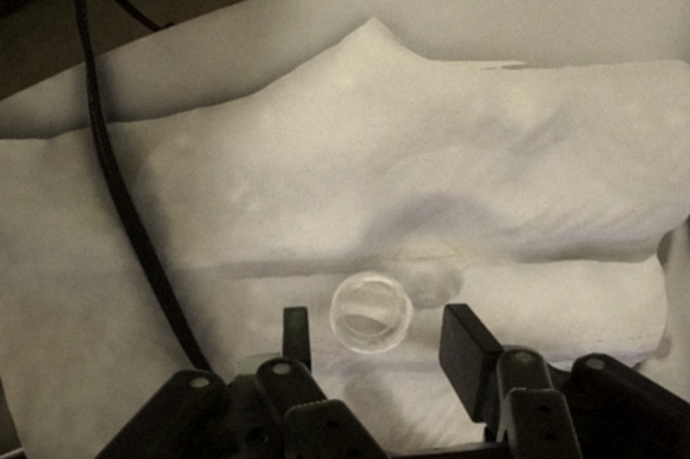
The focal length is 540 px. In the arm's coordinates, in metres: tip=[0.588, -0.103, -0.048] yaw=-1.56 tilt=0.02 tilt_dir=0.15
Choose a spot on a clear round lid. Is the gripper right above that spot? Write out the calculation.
Clear round lid: pixel (371, 293)
Going straight down, the gripper lands at: (359, 299)
Error right in the image ≈ 0.004 m
Error up in the image ≈ 0.002 m
Image right, in the arm's axes = (cos(yaw), sin(yaw)) = (cos(-1.56), sin(-1.56)) = (0.011, -1.000)
Image up, in the arm's axes = (-sin(yaw), cos(yaw)) = (1.000, 0.011)
Move = error right × image right + error up × image up = 0.004 × (0.011, -1.000) + 0.002 × (1.000, 0.011) = (0.002, -0.004) m
Goal = tip + move = (0.588, -0.103) + (0.002, -0.004) = (0.590, -0.107) m
Distance to move = √(0.002² + (-0.004)²) = 0.004 m
Lined up (within 0.02 m)? 0.004 < 0.02, so yes
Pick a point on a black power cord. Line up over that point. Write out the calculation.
Black power cord: pixel (135, 228)
Going straight down, the gripper lands at: (359, 299)
Error right in the image ≈ -0.082 m
Error up in the image ≈ 0.027 m
Image right, in the arm's axes = (cos(yaw), sin(yaw)) = (cos(-1.56), sin(-1.56)) = (0.011, -1.000)
Image up, in the arm's axes = (-sin(yaw), cos(yaw)) = (1.000, 0.011)
Move = error right × image right + error up × image up = -0.082 × (0.011, -1.000) + 0.027 × (1.000, 0.011) = (0.026, 0.082) m
Goal = tip + move = (0.588, -0.103) + (0.026, 0.082) = (0.614, -0.021) m
Distance to move = √(0.026² + 0.082²) = 0.086 m
Lined up before moving (within 0.02 m)? 0.086 ≥ 0.02, so no
